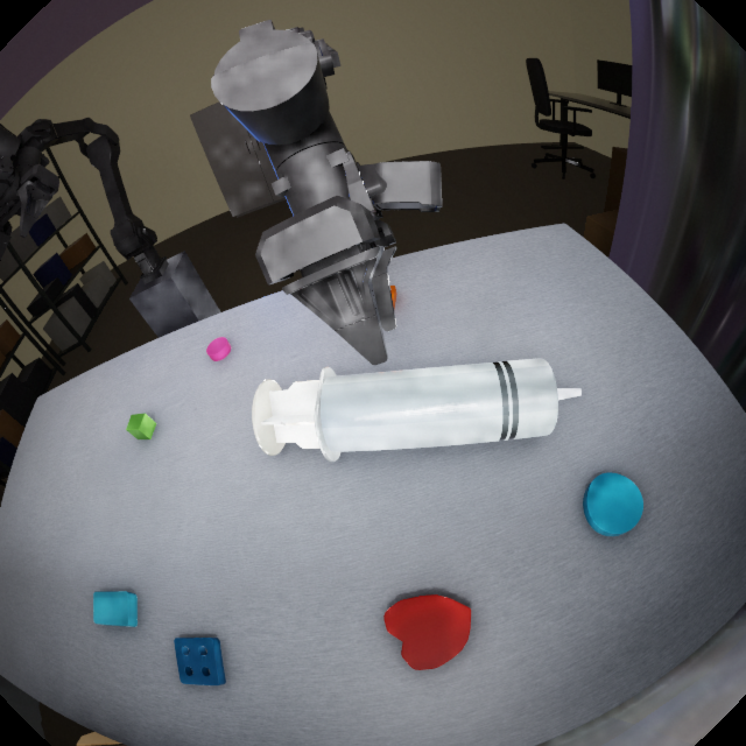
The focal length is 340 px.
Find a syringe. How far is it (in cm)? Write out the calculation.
Location: (345, 421)
Opposite edges: (415, 369), (418, 447)
Span in the image = sqrt((418 - 415)**2 + (447 - 369)**2) = 78 px
Real span ~ 6.3 cm
Distance from the camera = focal length * real span / span in the image = 340 * 6.3 / 78 = 27.5 cm
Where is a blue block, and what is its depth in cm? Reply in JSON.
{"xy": [202, 675], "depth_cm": 18.0}
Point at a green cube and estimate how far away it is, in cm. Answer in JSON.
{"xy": [140, 422], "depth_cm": 36.0}
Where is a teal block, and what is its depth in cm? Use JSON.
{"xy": [124, 603], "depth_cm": 22.3}
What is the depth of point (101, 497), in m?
0.33
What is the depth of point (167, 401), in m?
0.41
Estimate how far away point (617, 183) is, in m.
1.33
